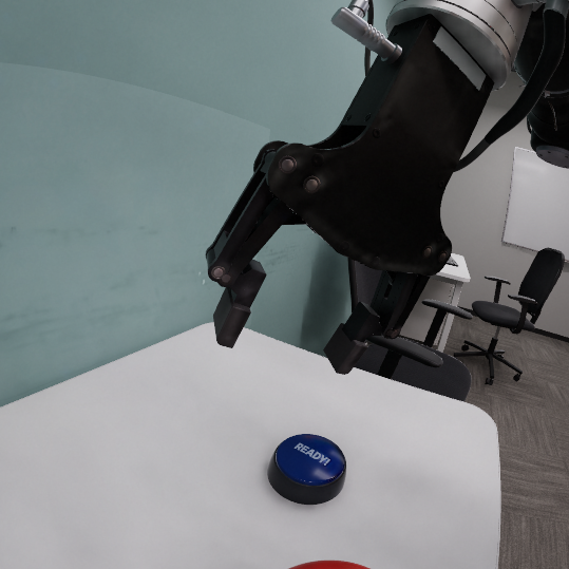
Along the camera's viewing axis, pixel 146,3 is 31.9cm out.
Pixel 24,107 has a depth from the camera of 24.7cm.
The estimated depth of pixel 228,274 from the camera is 10.7cm.
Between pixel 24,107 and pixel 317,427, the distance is 55.9cm.
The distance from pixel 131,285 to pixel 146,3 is 46.3cm.
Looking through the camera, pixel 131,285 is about 47.5cm away.
